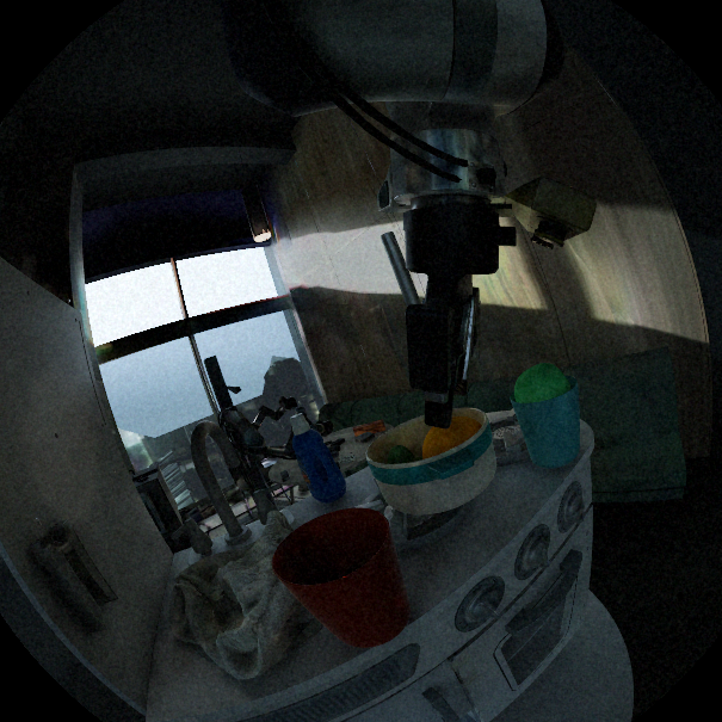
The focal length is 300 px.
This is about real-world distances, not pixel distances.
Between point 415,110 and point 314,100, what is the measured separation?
0.082 metres

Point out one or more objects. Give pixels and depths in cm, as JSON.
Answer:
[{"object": "teal cup", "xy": [553, 419], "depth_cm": 24.3}, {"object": "blue bottle", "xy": [329, 482], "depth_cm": 37.4}, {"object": "red cup", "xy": [347, 599], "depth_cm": 12.3}]

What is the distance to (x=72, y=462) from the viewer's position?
7.42 inches

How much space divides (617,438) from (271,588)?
189.3 centimetres

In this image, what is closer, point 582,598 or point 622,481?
point 582,598

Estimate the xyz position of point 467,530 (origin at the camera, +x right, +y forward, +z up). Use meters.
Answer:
(0.095, 0.233, -0.152)

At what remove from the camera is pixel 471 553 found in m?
0.201

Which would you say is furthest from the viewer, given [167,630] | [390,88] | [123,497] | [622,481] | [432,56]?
[622,481]

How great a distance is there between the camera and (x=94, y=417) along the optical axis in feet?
0.904

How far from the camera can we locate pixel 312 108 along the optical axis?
126 mm

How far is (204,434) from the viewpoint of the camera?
1.093 feet

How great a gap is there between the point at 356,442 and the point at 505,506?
1936 mm

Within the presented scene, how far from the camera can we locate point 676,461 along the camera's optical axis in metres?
0.808

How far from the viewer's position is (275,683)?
0.374ft

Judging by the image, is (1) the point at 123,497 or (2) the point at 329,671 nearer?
(2) the point at 329,671

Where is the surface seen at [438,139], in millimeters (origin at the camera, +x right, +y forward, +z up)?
(49, 157, 145)

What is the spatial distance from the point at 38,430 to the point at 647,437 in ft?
6.875

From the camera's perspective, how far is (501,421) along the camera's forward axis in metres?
0.419
